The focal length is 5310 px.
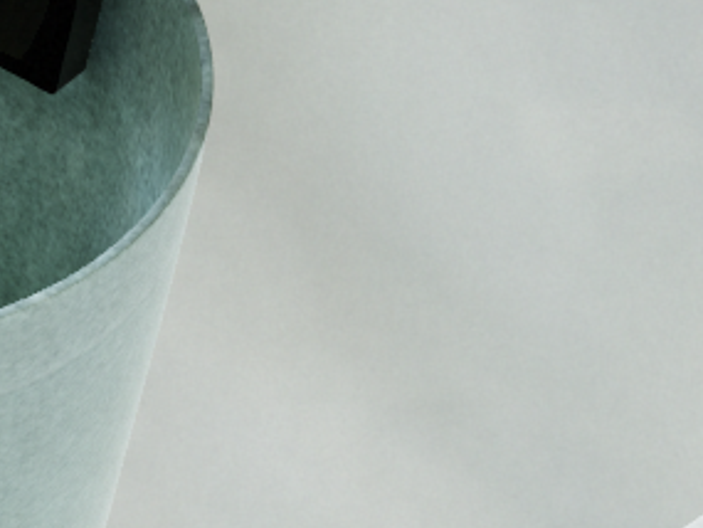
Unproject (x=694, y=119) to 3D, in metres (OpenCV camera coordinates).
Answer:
(0.046, -0.019, 0.713)

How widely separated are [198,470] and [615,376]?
0.261 ft

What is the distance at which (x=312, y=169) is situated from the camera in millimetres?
777

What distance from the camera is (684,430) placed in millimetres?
739

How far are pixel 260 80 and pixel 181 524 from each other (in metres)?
0.069

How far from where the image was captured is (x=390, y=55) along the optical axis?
2.474 ft

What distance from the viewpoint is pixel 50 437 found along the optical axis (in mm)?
619

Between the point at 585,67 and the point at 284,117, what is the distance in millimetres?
67

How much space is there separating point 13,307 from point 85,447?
0.041m

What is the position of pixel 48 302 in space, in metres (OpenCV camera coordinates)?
(-0.034, 0.004, 0.594)

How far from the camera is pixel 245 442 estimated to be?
2.600 feet

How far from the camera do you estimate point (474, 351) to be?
30.14 inches

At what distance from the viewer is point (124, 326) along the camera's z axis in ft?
2.016

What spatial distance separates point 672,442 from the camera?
2.433 feet

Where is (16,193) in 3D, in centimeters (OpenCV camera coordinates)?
(-4.3, -0.9, 67.6)

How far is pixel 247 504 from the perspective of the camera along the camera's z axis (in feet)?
2.593
